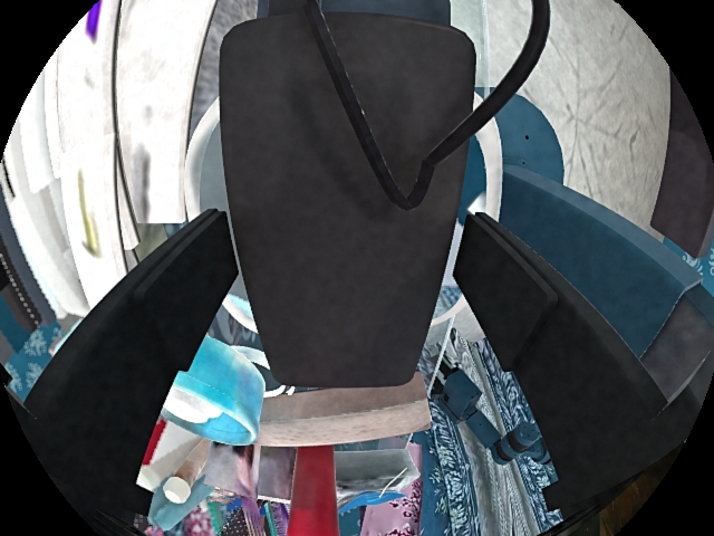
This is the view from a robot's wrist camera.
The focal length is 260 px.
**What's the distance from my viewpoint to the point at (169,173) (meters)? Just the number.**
0.09

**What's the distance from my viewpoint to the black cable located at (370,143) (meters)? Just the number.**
0.05

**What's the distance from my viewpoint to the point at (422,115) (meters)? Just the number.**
0.05

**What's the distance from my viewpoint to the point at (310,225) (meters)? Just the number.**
0.07

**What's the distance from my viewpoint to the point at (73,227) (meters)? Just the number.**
0.08

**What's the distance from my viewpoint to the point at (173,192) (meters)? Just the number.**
0.10

